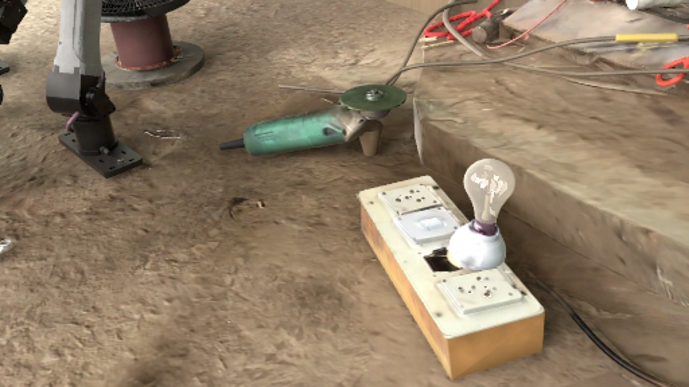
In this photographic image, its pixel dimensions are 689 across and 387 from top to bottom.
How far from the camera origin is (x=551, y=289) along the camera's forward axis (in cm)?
93.4

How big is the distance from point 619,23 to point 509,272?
61.6 centimetres

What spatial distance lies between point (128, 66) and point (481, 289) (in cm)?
104.0

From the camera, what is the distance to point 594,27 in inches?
51.95

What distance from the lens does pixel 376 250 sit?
3.382 feet

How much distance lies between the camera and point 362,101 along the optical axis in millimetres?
1205

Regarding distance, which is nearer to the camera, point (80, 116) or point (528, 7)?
point (80, 116)

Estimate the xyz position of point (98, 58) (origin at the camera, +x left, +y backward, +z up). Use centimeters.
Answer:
(39.8, -127.1, 21.9)

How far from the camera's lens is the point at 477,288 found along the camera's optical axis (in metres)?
0.860

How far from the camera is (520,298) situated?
0.844 meters

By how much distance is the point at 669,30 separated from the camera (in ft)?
4.085

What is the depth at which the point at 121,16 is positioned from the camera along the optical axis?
1.492 metres

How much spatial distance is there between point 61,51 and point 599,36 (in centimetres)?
85.4

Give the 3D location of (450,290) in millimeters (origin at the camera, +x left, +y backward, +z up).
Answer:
(-116, -859, -107)

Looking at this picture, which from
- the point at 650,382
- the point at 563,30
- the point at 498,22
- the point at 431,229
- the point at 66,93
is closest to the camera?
the point at 650,382

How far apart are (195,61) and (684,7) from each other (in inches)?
37.11

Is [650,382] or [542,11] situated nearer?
[650,382]
